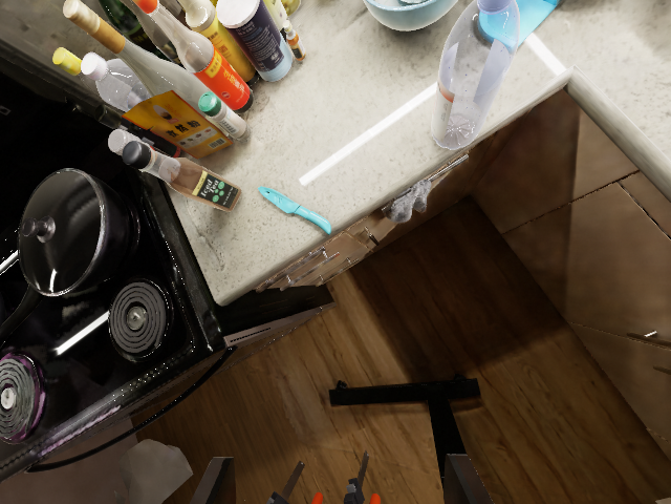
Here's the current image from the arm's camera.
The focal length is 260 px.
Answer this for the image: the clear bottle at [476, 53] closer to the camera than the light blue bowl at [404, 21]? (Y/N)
Y

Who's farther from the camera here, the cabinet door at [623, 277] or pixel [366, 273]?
pixel [366, 273]

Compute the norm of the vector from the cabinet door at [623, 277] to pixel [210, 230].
0.981 m

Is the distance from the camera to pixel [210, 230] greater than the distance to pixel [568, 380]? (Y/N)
N

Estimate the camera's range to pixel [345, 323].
1.340 m

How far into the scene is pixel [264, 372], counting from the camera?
1.437 m

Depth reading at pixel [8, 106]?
0.475 m

